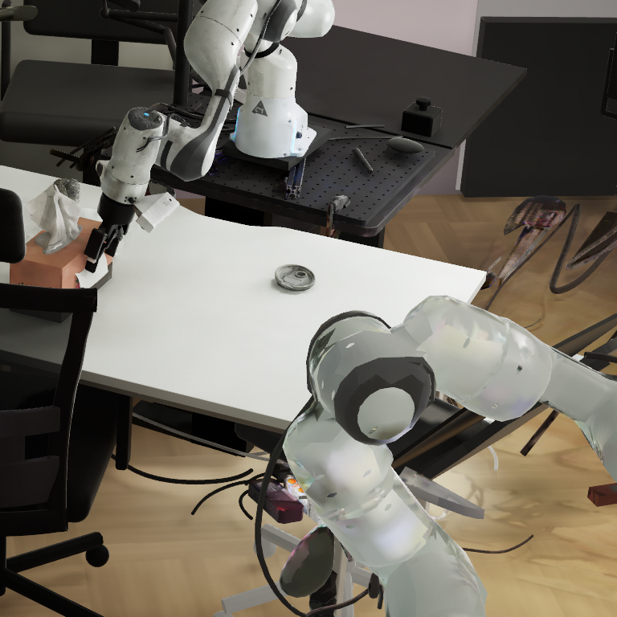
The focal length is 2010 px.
Can you tell me whether the white tissue at 68,215 or the spot at pixel 392,105 is closer to the camera?
(a) the spot at pixel 392,105
(b) the white tissue at 68,215
(b)
the depth at the spot at pixel 109,308?
(a) 4.06 m
(b) 2.35 m
(a)
How far is the spot at pixel 405,165 from me, looking through this camera?
(a) 7.93 m
(b) 4.79 m
(c) 13.12 m
(b)
